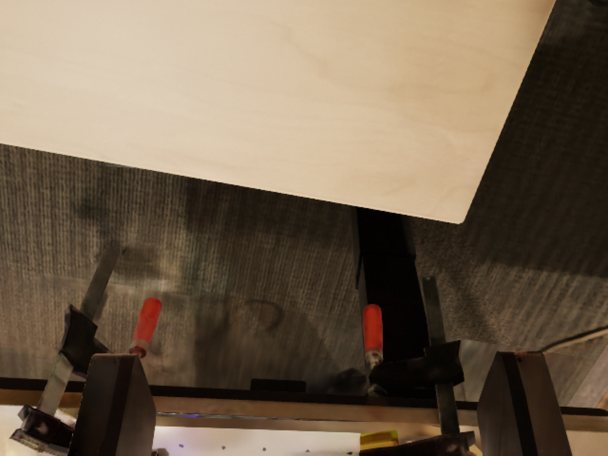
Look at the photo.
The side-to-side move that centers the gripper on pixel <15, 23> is sixteen centimetres left.
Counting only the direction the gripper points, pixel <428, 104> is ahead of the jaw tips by twenty-five centimetres.
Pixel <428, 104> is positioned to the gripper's right.
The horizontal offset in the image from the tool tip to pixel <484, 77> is ten centimetres right.
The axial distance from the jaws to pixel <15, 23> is twenty-six centimetres.
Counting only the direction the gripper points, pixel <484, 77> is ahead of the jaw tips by twenty-five centimetres.
